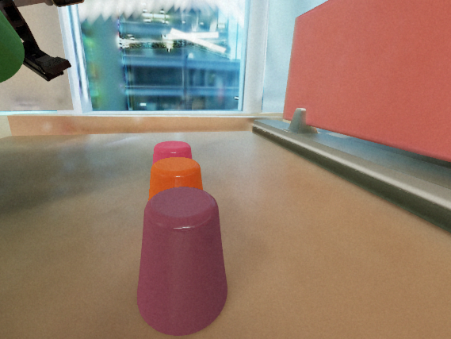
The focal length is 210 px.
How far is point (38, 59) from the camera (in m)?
0.20
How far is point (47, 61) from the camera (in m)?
0.20
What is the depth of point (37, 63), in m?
0.21
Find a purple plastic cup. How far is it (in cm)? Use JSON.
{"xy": [173, 252], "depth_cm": 13.7}
